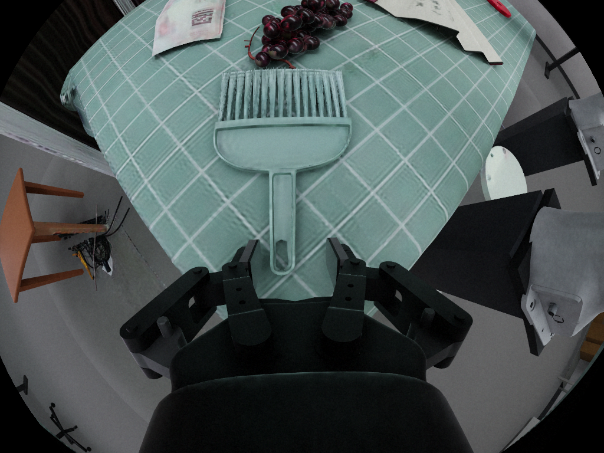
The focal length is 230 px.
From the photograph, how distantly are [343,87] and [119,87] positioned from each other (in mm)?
273

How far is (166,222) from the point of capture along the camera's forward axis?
0.579ft

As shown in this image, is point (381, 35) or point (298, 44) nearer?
point (298, 44)

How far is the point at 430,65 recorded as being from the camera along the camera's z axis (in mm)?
197

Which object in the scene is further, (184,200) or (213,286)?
(184,200)

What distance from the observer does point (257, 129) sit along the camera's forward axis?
0.178 meters

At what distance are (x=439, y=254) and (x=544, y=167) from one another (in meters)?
0.513

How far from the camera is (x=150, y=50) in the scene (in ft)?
0.604

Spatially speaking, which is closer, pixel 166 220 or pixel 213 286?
pixel 213 286

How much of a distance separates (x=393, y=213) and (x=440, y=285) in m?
0.371

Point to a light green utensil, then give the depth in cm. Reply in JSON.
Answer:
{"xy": [263, 153], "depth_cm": 17.8}

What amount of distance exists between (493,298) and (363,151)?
32.9 centimetres

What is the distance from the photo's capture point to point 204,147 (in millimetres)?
181

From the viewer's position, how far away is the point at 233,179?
181mm

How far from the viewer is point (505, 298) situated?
0.235 meters

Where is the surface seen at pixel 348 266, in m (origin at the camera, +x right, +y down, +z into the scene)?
(0.023, 0.020, 0.112)

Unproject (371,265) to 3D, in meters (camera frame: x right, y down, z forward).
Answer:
(0.059, 0.033, 0.182)

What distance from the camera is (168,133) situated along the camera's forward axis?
18.1cm
